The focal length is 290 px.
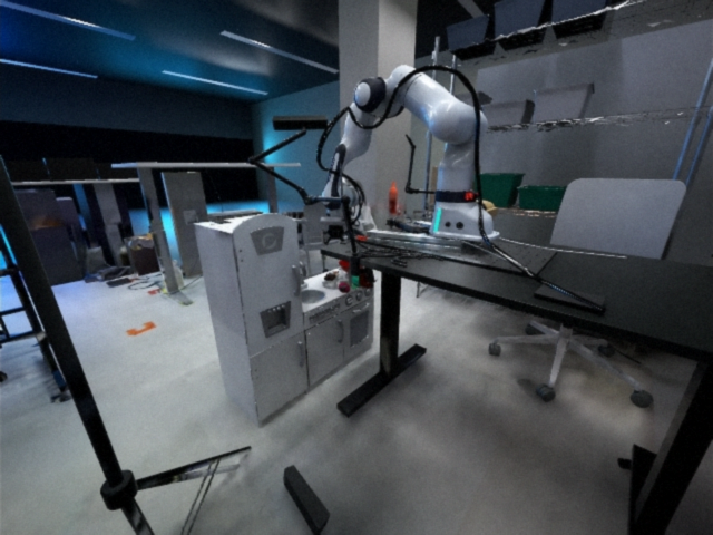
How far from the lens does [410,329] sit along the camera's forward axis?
1.914 metres

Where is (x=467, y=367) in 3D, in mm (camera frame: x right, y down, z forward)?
(592, 533, 1544)

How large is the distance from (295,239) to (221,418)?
837 millimetres

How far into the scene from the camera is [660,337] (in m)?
0.474

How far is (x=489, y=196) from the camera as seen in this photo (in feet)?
6.272

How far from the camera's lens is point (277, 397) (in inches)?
47.61

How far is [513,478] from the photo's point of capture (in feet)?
3.236

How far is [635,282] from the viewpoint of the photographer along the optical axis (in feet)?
2.279

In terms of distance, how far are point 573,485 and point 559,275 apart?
0.767 m

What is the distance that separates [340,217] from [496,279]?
2.478 feet

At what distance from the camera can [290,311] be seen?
115.7cm

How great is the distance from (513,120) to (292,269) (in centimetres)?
160.5

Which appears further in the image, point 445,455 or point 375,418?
point 375,418

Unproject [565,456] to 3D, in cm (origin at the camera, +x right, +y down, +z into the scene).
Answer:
(76.8, 69.4, 106.2)

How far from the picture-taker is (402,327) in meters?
1.941

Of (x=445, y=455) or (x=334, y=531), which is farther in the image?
(x=445, y=455)

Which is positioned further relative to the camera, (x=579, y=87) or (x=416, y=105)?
(x=579, y=87)
